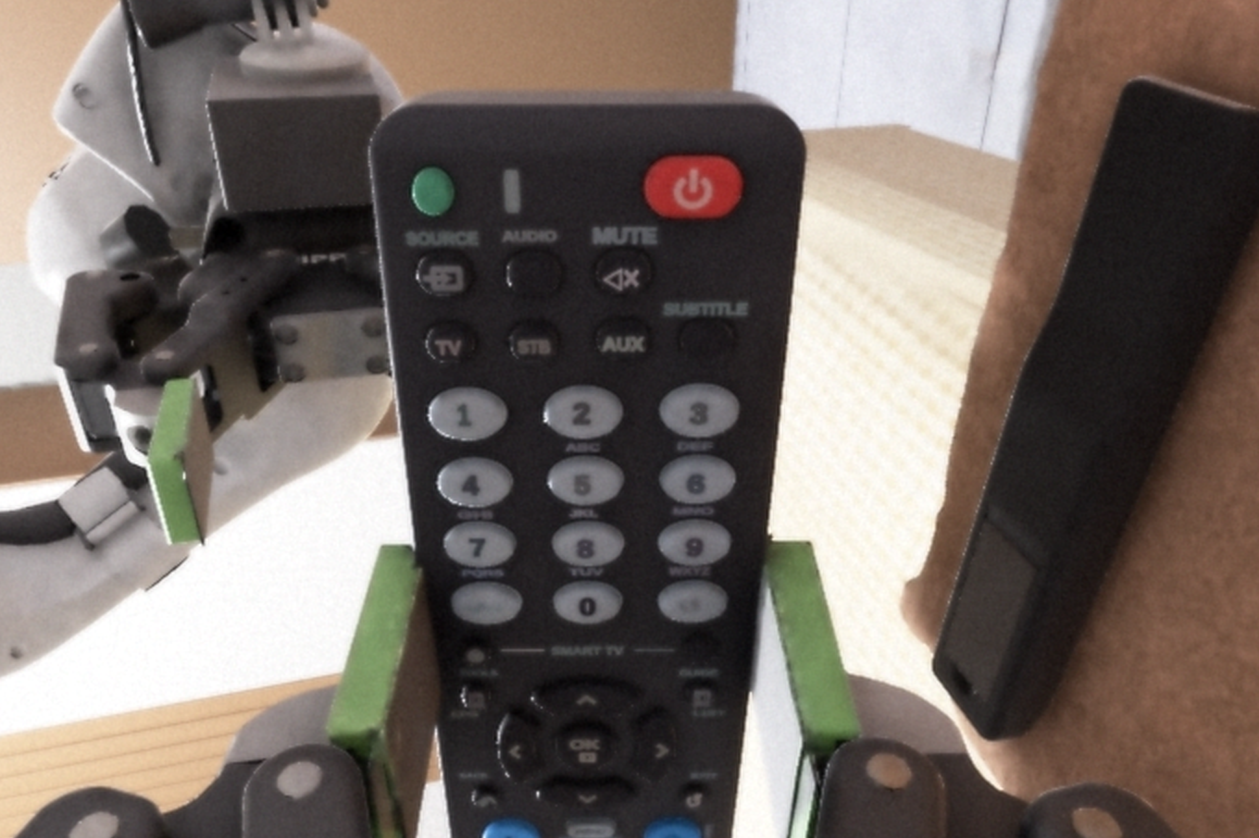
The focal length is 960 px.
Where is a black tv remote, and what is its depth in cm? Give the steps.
Location: (1054, 502)
Opposite edges: (1014, 386), (1162, 439)
Size in pixels = √((1162 - 1014)² + (439 - 386)²) = 157 px
Real size ≈ 4.6 cm
Depth = focal length × real size / size in pixels = 960 × 4.6 / 157 = 28.1 cm
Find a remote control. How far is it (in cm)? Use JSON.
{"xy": [567, 583], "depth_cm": 13.1}
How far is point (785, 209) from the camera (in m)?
0.11
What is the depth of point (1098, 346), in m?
0.28
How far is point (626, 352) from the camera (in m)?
0.11
